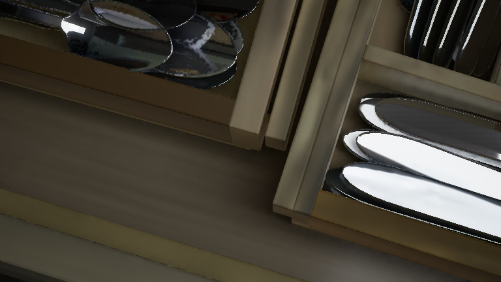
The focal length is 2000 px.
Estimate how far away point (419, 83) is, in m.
0.891
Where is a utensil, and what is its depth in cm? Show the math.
Pixel: (432, 116)
Edge pixels: (435, 143), (445, 106)
Size in the image = √((445 - 435)² + (143 - 106)²) = 38 px
True size ≈ 1.8 cm
Depth = focal length × true size / size in the image = 2000 × 1.8 / 38 = 94.7 cm
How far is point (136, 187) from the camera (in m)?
0.932
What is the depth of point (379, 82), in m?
0.920
